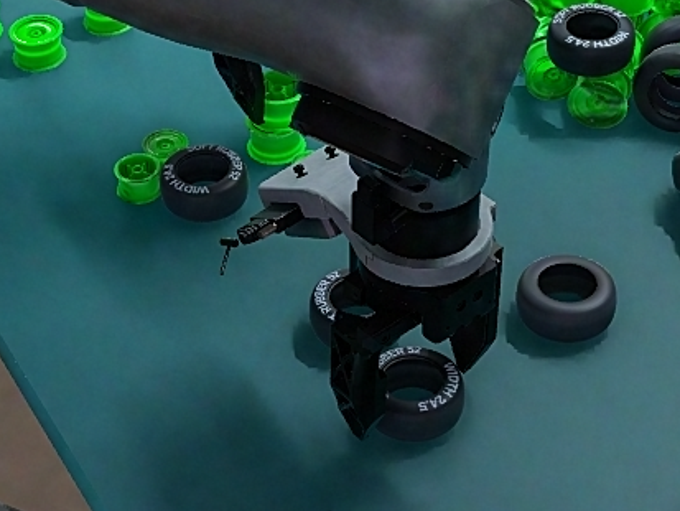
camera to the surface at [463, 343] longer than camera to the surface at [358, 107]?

yes

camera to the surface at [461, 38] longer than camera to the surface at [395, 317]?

no

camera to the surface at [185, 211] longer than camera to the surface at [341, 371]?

yes

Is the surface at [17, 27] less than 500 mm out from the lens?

no

